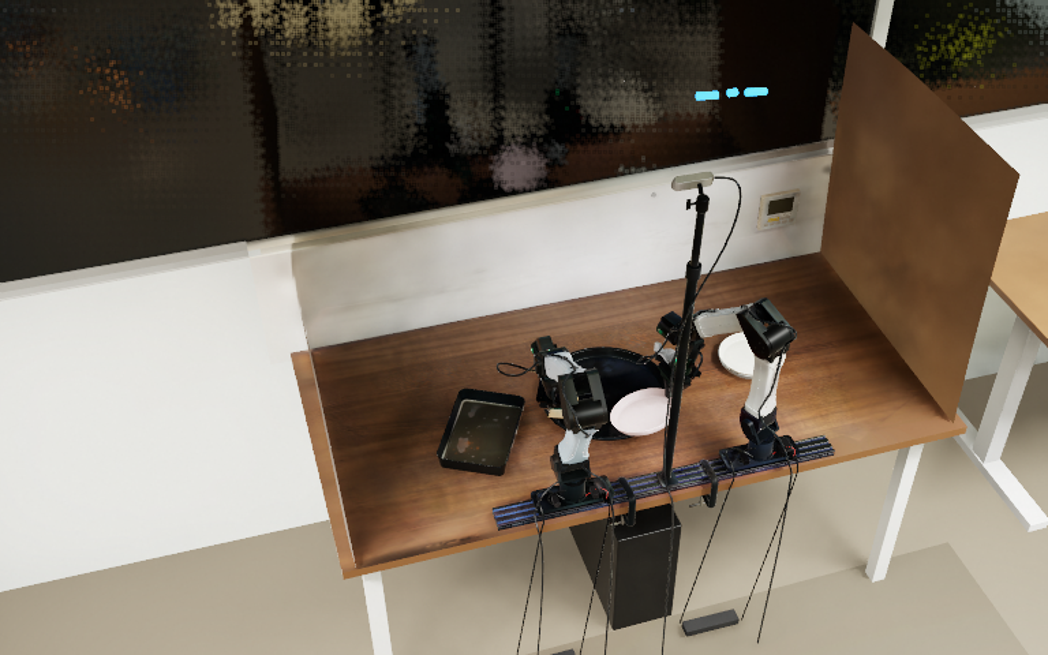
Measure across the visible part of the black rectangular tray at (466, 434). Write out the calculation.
Real size: about 18.4 cm
Edge pixels: (447, 421), (514, 441)
Size in the image = sqrt((514 - 447)^2 + (441 - 421)^2) = 70 px
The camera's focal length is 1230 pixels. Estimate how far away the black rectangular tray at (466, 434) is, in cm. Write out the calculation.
Depth = focal length * real size / size in the image = 1230 * 18.4 / 70 = 323.3 cm
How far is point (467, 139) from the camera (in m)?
3.260
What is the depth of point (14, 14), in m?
2.722
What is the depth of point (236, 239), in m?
3.258
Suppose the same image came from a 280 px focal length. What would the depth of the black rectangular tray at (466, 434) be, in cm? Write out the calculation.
Depth = focal length * real size / size in the image = 280 * 18.4 / 70 = 73.6 cm
